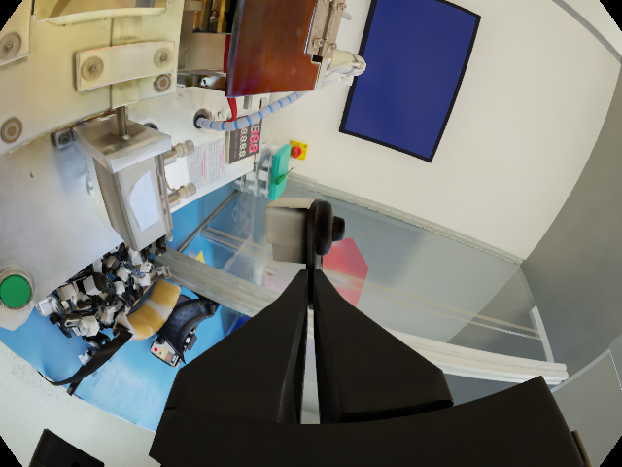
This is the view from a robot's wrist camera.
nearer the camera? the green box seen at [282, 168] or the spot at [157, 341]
Should be the spot at [157, 341].
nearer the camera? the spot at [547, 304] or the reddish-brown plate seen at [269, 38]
Should be the reddish-brown plate seen at [269, 38].
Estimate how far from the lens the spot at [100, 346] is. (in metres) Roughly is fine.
It's about 0.24 m away.
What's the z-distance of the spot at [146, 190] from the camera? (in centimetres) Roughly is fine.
About 9 cm from the camera.
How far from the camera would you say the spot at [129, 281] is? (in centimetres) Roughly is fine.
Roughly 31 cm from the viewpoint.
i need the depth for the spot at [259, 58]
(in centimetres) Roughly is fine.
It's roughly 11 cm from the lens.
